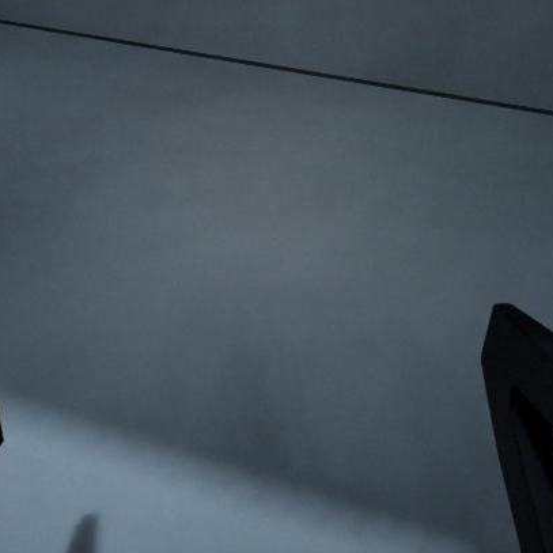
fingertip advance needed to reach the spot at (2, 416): 5.4 centimeters.
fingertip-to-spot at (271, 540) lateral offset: 1.2 centimeters to the right.
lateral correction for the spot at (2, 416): Left.
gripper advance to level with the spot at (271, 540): 1.5 centimeters.
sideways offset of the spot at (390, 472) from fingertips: 4.7 centimeters to the right.
